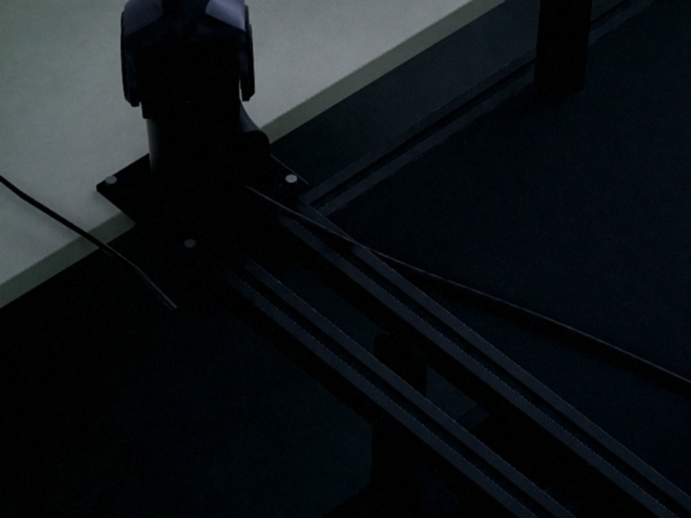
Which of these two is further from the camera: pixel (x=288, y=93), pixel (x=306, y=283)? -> pixel (x=306, y=283)
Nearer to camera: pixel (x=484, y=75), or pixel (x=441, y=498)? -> pixel (x=441, y=498)
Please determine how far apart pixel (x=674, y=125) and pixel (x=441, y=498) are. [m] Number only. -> 0.56
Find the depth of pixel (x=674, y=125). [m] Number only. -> 2.13
